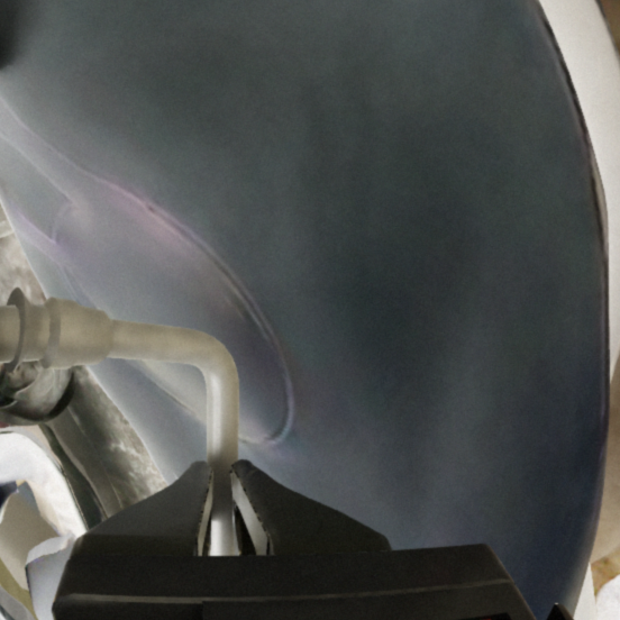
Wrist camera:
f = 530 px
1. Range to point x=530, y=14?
6.7 inches.
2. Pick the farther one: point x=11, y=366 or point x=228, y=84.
Point x=228, y=84.
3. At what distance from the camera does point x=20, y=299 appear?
3.7 inches.
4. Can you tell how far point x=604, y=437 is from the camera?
8.8 inches.
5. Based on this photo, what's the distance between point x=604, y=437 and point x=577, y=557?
2.4 inches.
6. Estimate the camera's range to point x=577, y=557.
8.8 inches.
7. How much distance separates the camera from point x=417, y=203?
7.6 inches.
